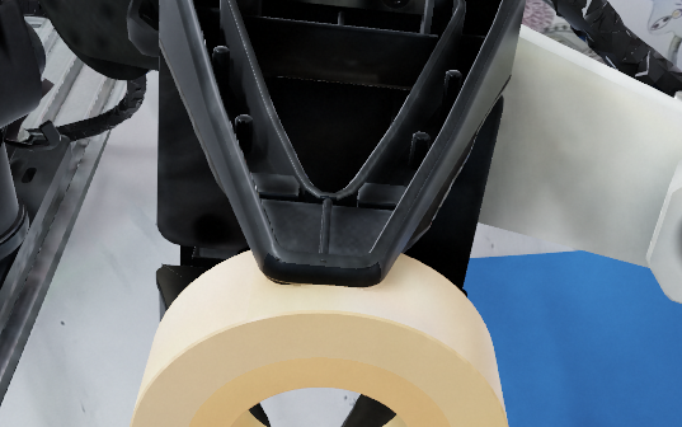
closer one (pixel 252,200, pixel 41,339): Pixel 252,200
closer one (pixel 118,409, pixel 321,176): Pixel 321,176
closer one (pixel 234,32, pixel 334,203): Pixel 334,203
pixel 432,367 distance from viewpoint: 118 millimeters
